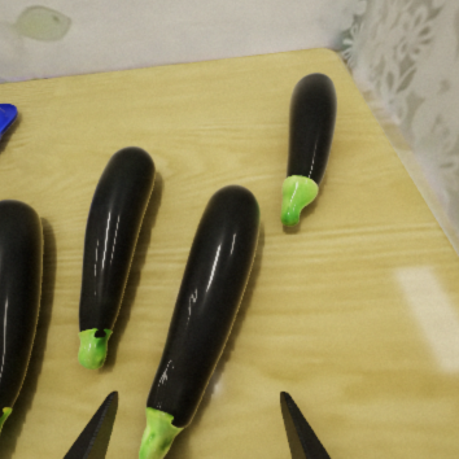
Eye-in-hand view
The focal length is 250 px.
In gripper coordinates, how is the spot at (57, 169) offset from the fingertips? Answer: The fingertips need to go 0.151 meters left, 0.050 meters up and 0.195 meters forward.
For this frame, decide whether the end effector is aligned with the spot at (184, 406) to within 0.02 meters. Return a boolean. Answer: false
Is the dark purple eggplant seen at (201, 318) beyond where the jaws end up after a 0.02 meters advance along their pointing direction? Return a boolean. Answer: true
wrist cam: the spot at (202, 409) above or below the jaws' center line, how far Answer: Should be 0.057 meters down.
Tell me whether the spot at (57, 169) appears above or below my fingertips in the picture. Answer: The spot at (57, 169) appears above the fingertips in the picture.
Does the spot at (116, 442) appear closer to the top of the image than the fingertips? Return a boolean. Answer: False.
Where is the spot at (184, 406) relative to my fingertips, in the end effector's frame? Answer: Measured from the fingertips in the gripper's frame, the spot at (184, 406) lies 0.008 meters left, 0.037 meters down and 0.022 meters forward.
